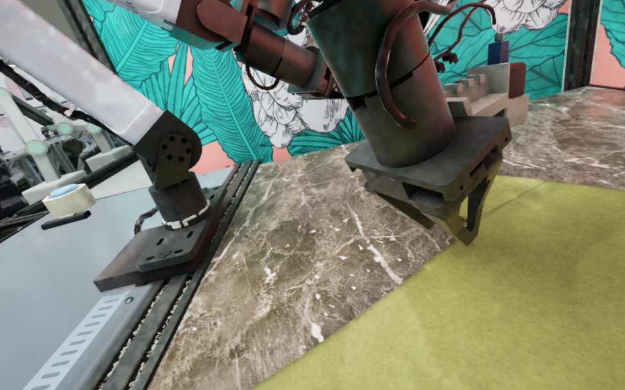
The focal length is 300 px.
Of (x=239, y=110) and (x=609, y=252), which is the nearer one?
(x=609, y=252)

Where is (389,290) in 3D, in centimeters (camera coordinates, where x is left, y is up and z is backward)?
(-6.7, -8.2, -25.8)

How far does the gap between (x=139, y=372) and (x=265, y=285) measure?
12.3 cm

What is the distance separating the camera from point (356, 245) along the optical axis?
1.067 ft

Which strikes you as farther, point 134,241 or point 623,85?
point 623,85

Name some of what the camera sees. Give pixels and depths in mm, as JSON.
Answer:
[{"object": "black rectangular bar", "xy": [75, 216], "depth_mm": 619}]

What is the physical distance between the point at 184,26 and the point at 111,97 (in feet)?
0.375

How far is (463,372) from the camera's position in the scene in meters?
0.180

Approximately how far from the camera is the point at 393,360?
0.197 meters

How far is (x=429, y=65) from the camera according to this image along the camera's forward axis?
165 millimetres

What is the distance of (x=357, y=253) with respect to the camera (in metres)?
0.312

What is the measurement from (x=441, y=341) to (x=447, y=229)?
75 millimetres

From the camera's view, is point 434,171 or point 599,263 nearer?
point 434,171

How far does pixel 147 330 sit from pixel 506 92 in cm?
37.6

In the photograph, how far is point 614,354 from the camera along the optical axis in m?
0.168

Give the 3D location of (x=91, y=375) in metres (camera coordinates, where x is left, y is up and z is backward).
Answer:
(0.189, -0.154, -0.258)

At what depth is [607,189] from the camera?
0.964 ft

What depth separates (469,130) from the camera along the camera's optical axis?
0.614ft
